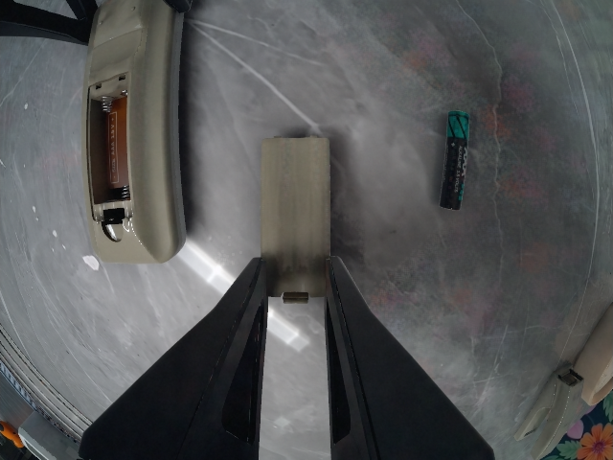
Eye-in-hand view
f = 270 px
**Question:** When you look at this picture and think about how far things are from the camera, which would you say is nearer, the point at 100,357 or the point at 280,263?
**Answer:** the point at 280,263

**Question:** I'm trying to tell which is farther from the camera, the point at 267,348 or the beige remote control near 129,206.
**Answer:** the point at 267,348

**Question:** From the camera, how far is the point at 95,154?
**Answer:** 0.085 m

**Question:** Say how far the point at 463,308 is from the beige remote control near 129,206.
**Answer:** 0.165 m

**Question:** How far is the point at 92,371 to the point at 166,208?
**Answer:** 0.167 m

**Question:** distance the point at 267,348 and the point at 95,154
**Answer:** 0.123 m

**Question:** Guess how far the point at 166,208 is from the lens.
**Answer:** 0.093 m

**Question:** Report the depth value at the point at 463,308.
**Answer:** 0.126 m

